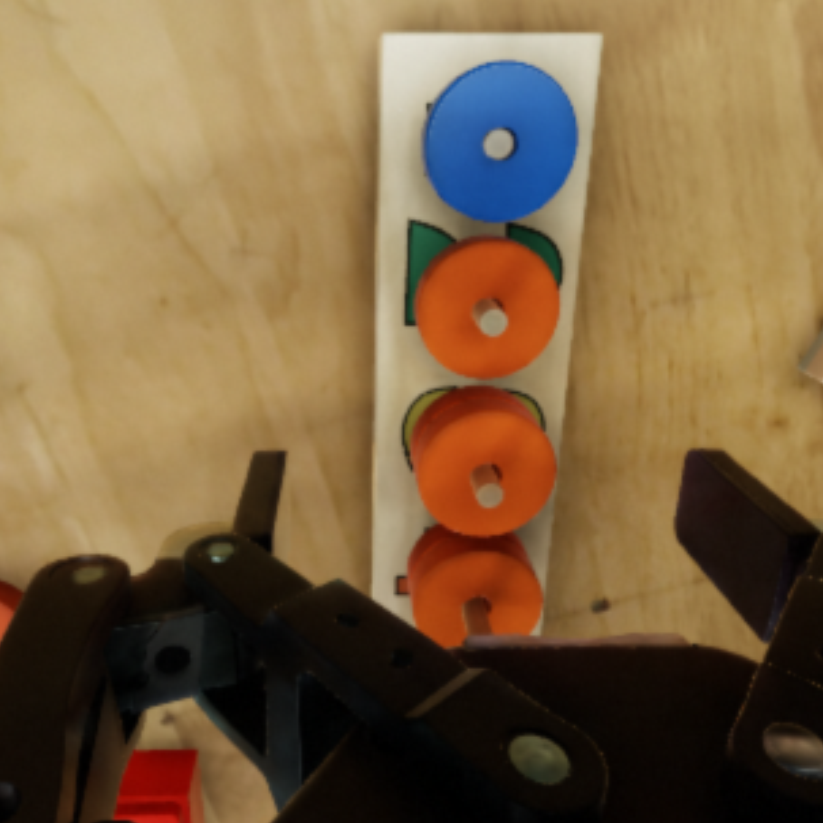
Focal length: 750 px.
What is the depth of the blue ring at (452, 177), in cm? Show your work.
Physical size ≈ 3.6 cm
Edge pixels: (442, 198), (556, 84)
Size in pixels = √((556 − 442)² + (198 − 84)²) = 161 px
Distance = focal length × physical size ÷ size in pixels = 750 × 3.6 ÷ 161 = 16.8 cm
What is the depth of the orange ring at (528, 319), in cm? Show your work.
Physical size ≈ 3.6 cm
Edge pixels: (434, 358), (537, 255)
Size in pixels = √((537 − 434)² + (358 − 255)²) = 146 px
Distance = focal length × physical size ÷ size in pixels = 750 × 3.6 ÷ 146 = 18.5 cm
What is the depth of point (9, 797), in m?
0.073
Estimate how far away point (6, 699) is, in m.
0.083
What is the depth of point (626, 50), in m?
0.191
